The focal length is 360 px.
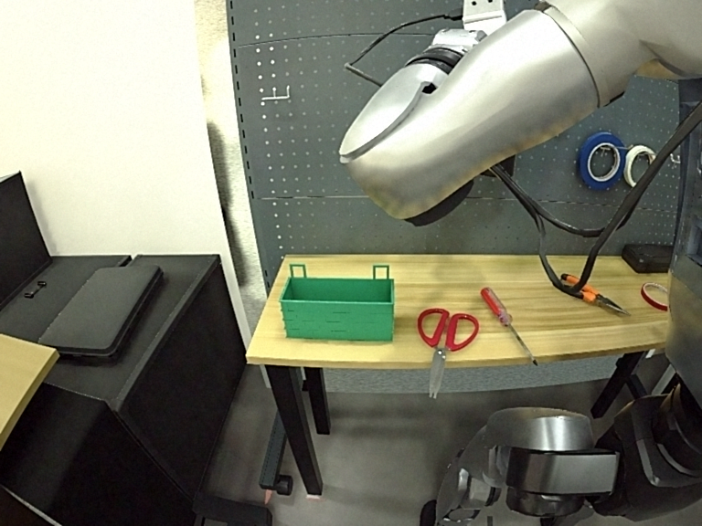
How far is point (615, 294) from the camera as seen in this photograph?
0.564 m

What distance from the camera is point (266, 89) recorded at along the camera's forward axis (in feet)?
1.864

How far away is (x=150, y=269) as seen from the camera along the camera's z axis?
851mm

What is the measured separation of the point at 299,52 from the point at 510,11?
372 mm

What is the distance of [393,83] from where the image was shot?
0.212m

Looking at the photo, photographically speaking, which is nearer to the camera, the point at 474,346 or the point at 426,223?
the point at 426,223

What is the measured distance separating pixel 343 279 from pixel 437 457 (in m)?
0.711

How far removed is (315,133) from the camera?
60.7 cm

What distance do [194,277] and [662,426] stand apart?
99.6cm

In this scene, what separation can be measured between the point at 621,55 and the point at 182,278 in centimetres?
99.9

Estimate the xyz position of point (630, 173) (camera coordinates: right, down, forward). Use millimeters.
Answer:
(569, -182, 555)

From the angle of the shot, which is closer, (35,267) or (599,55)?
(599,55)

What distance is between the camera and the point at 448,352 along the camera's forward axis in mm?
484

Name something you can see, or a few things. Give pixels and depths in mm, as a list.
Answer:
- red handled screwdriver (485, 295): 565 mm
- green bin (339, 307): 484 mm
- red handled scissors (452, 346): 483 mm
- blue tape roll (600, 137): 534 mm
- flat case (99, 325): 651 mm
- black tool case (652, 258): 600 mm

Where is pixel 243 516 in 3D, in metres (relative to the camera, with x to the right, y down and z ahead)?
(-0.270, 0.638, 0.712)

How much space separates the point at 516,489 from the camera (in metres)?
0.277

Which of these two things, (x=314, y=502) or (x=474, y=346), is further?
(x=314, y=502)

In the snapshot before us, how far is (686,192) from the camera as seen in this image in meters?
0.163
